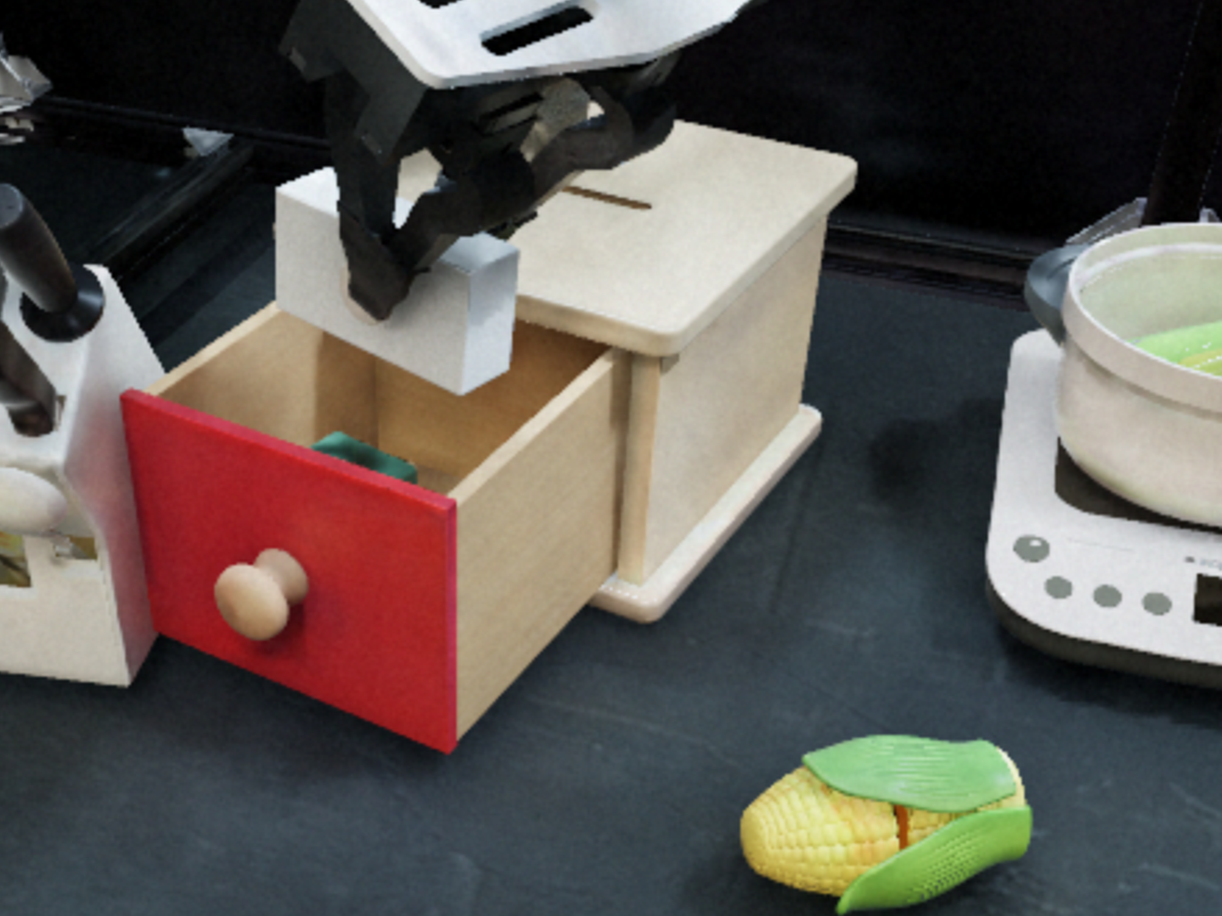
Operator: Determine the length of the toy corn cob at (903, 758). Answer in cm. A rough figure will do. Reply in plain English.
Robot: I'd put the toy corn cob at (903, 758) at 6 cm.
